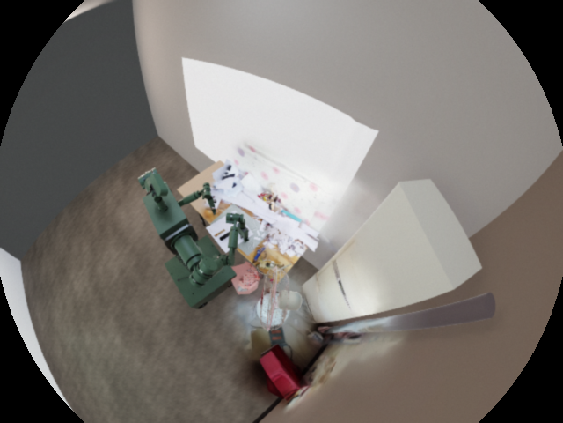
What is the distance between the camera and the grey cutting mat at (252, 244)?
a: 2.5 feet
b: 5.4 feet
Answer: b: 5.4 feet
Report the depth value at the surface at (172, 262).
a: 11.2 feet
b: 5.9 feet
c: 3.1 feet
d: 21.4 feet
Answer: b: 5.9 feet
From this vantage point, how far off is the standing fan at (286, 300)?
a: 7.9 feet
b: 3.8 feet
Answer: b: 3.8 feet
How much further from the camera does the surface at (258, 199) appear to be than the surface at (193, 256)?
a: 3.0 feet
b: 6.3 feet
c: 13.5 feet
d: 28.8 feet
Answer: a: 3.0 feet
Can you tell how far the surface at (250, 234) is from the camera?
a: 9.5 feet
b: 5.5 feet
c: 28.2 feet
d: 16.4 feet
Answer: b: 5.5 feet
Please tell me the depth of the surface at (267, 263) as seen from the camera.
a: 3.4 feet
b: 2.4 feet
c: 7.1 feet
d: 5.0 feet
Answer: d: 5.0 feet
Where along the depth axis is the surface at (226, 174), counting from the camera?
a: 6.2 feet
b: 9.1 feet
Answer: a: 6.2 feet
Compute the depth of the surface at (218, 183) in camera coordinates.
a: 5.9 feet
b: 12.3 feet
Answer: a: 5.9 feet
